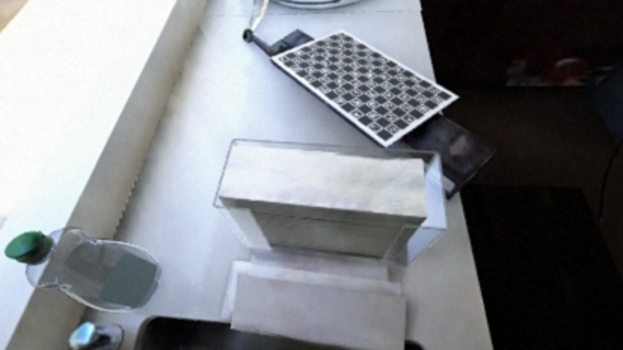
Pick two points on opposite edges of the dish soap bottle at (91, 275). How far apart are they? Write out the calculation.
Real span ≈ 8.0 cm
Endpoints: (82, 304), (104, 238)
Span in pixels = √((104 − 82)² + (304 − 238)²) = 70 px
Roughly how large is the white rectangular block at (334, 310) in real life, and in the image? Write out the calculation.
Real span ≈ 26.0 cm
Endpoints: (226, 290), (405, 324)
Span in pixels = √((405 − 226)² + (324 − 290)²) = 182 px
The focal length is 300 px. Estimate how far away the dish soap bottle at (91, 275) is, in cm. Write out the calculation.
Depth = focal length × real span / span in pixels = 300 × 8.0 / 70 = 34.3 cm
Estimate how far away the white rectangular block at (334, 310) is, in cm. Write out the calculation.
Depth = focal length × real span / span in pixels = 300 × 26.0 / 182 = 42.9 cm
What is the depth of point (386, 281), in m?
0.45
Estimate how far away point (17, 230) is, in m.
0.44
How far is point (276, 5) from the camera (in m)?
0.85
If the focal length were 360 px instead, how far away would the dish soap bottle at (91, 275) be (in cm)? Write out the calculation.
Depth = focal length × real span / span in pixels = 360 × 8.0 / 70 = 41.1 cm
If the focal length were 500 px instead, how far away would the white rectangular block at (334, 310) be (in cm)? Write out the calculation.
Depth = focal length × real span / span in pixels = 500 × 26.0 / 182 = 71.4 cm
